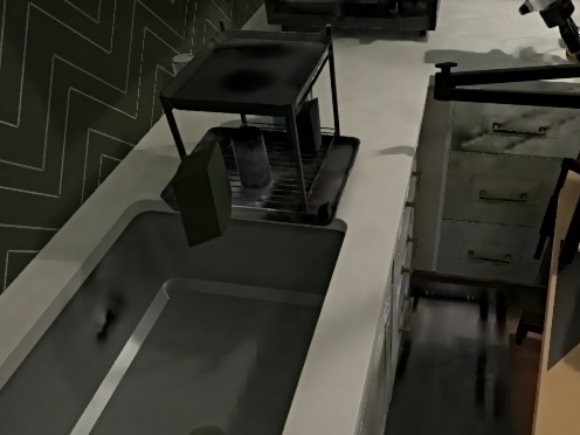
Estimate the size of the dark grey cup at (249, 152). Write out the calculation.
True size ≈ 12.2 cm
Edges: (244, 126), (259, 192)
Size in the image = √((259 - 244)² + (192 - 126)²) = 68 px
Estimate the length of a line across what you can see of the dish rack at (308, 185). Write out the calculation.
True size ≈ 39.3 cm
Edges: (238, 29), (268, 220)
Size in the image = √((268 - 238)² + (220 - 29)²) = 193 px
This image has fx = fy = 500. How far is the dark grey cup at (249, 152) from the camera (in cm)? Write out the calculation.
Distance from the camera = focal length · true size / size in the image = 500 · 12.2 / 68 = 89.7 cm
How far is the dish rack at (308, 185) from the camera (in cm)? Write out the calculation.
Distance from the camera = focal length · true size / size in the image = 500 · 39.3 / 193 = 101.8 cm
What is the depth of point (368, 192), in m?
1.011
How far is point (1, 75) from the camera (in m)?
0.801
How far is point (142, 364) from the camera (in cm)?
104.1
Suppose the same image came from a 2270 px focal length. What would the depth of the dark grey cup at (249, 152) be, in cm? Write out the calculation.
Distance from the camera = focal length · true size / size in the image = 2270 · 12.2 / 68 = 407.3 cm
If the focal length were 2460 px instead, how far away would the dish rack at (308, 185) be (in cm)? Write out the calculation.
Distance from the camera = focal length · true size / size in the image = 2460 · 39.3 / 193 = 500.9 cm
